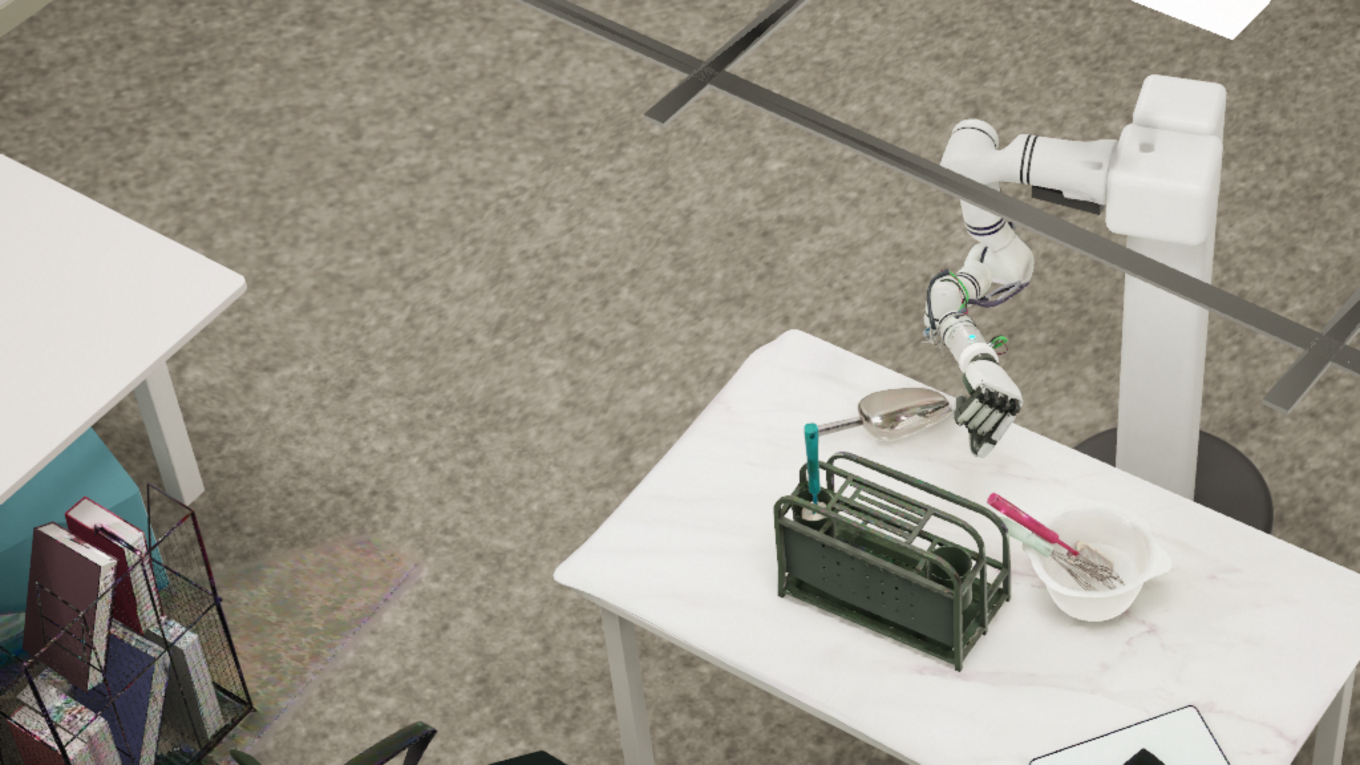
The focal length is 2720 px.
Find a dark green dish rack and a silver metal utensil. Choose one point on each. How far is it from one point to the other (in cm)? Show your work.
Dark green dish rack: pixel (887, 593), depth ≈ 443.0 cm
Silver metal utensil: pixel (874, 412), depth ≈ 485.6 cm
Offset across the image ≈ 29.0 cm
Depth offset = 485.6 − 443.0 = 42.6 cm
Total distance = √(offset across the image² + depth offset²) = √(29.0² + 42.6²) = 51.5 cm
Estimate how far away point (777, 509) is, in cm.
443.1
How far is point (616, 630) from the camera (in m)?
4.747
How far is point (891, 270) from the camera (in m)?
6.155
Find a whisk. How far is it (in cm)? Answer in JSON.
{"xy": [1033, 539], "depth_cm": 445.2}
